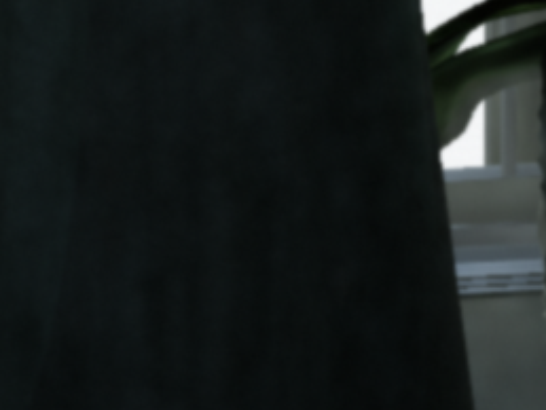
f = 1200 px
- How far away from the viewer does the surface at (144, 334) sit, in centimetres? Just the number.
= 11.0
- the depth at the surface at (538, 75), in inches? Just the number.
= 8.0
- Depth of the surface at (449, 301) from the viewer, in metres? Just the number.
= 0.136
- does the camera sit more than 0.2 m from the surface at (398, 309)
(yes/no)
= no
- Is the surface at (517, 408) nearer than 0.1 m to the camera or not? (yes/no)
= no
